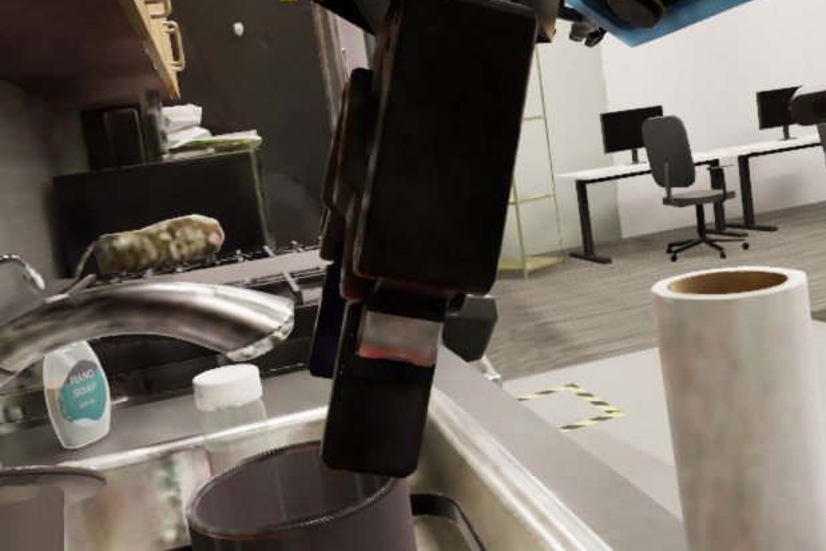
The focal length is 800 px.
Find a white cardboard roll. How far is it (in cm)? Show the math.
Position in the image: (715, 369)
Edge pixels: (668, 421), (820, 404)
Size in pixels = sqrt((820 - 668)^2 + (421 - 404)^2) = 153 px
Actual size: about 5.1 cm
Distance = focal length * actual size / size in pixels = 800 * 5.1 / 153 = 26.7 cm
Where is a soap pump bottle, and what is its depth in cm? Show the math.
Position in the image: (71, 379)
Edge pixels: (47, 405), (108, 384)
Size in pixels = sqrt((108 - 47)^2 + (405 - 384)^2) = 65 px
Actual size: about 6.8 cm
Distance = focal length * actual size / size in pixels = 800 * 6.8 / 65 = 83.7 cm
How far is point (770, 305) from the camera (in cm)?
26.2
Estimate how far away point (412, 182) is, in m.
0.149
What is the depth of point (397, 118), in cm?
14.9
